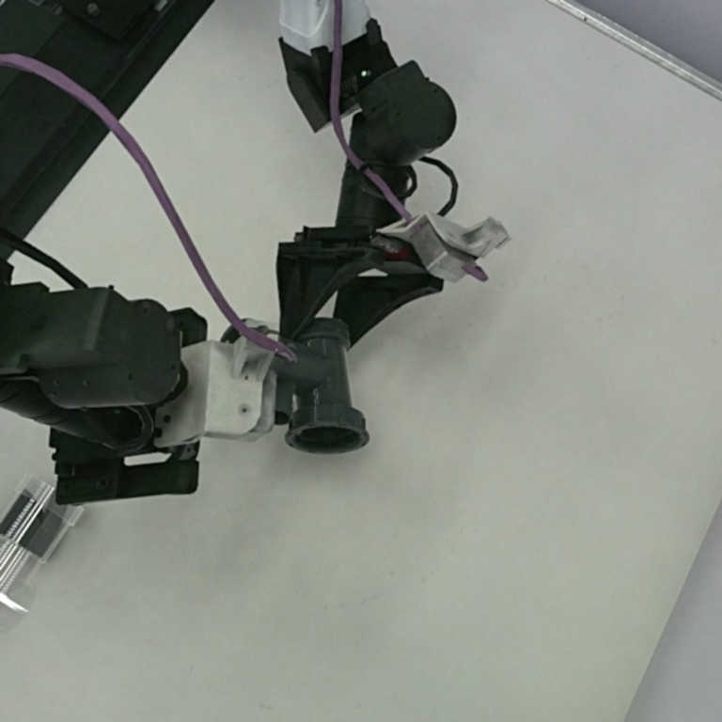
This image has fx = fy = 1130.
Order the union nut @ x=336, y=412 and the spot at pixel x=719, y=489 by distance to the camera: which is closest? union nut @ x=336, y=412
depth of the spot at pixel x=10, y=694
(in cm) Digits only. 92.1
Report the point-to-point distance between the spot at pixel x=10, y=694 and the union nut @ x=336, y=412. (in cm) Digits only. 35.2
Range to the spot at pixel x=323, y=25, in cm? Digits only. 89.4
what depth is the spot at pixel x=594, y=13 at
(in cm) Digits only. 130.4
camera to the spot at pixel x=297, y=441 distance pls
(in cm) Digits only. 95.0
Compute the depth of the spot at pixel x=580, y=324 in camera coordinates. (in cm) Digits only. 113.3
